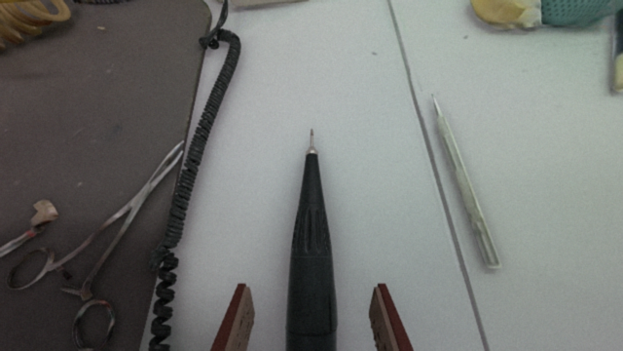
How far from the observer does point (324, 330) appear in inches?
4.04

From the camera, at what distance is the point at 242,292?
9.2cm

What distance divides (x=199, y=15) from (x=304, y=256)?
0.853 feet

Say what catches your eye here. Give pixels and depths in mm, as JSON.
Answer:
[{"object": "black coiled cord", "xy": [205, 122], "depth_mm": 162}, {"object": "locking forceps", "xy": [69, 289], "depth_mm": 123}]

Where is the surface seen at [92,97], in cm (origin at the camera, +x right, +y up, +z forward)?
(-19.2, 6.8, 17.7)

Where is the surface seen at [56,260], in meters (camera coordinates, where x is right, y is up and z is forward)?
(-0.169, -0.057, 0.134)

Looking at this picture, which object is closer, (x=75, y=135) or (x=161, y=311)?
(x=161, y=311)

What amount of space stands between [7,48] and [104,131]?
15.3 centimetres

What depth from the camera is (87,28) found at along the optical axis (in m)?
0.203

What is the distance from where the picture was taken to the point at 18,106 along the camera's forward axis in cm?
17.4

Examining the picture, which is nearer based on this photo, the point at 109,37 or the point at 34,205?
the point at 34,205

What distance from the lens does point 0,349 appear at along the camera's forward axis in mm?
120

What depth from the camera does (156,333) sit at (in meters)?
0.116

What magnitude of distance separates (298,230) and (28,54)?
31.0 centimetres

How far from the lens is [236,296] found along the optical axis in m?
0.090

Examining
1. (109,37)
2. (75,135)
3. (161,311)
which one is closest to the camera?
(161,311)

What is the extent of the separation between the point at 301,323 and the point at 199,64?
223 millimetres

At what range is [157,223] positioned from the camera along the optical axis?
143 millimetres
